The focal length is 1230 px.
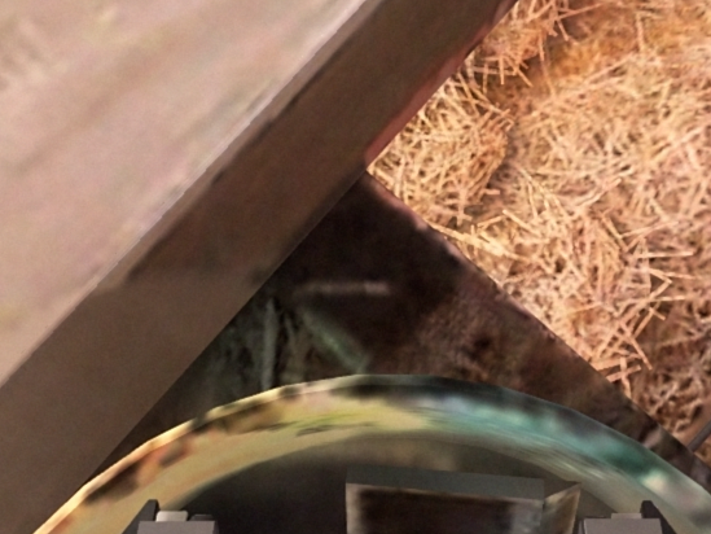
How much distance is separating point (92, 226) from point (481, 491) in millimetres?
59

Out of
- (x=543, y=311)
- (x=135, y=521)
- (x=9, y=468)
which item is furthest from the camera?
(x=543, y=311)

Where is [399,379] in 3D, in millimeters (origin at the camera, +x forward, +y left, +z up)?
(126, -5, -11)

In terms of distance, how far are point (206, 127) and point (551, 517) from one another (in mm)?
65

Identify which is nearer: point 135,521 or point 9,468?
point 135,521

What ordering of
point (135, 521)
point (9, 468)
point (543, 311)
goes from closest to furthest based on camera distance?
1. point (135, 521)
2. point (9, 468)
3. point (543, 311)

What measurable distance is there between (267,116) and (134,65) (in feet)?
0.061

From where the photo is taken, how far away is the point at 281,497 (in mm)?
150

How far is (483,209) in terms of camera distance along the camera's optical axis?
1010mm

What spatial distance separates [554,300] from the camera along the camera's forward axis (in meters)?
0.898

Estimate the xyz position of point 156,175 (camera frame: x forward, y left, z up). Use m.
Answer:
(0.159, 0.025, 0.012)

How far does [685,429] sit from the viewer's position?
887 mm

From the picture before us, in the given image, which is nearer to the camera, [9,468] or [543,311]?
[9,468]

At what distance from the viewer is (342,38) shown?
16.6cm

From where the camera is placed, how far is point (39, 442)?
178 mm

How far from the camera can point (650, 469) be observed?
122 mm

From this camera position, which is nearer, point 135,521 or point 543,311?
point 135,521

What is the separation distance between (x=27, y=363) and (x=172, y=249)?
25 mm

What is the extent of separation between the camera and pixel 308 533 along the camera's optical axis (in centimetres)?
14.9

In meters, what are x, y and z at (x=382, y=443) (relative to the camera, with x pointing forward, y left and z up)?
(0.151, -0.003, -0.021)

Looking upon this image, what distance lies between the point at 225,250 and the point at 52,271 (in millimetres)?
37

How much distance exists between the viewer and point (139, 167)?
6.26 inches

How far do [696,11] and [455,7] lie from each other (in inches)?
32.89
